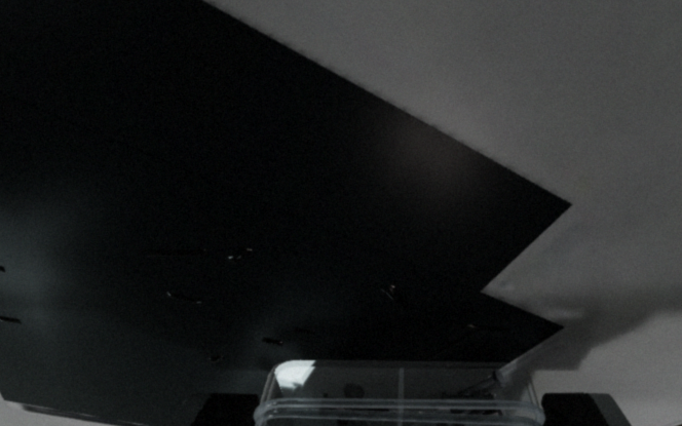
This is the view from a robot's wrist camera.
Q1. Which one is deeper in the image, the surface at (653,177) or the surface at (493,354)? Format: JSON
A1. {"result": "surface at (493,354)"}

Q2. Tell me the distance between the camera and the surface at (552,377). Give it in metres. Format: JSON
A2. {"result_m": 0.085}

Q3. What is the depth value of the surface at (672,343)? Give it in metres. Format: JSON
A3. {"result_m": 0.068}

Q4. distance from the surface at (653,177) to the surface at (552,377)? Give it in metres. Format: JSON
A4. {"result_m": 0.068}

Q5. At what distance from the camera does the surface at (243,287) appear? Give it in metres. Format: JSON
A5. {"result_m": 0.075}

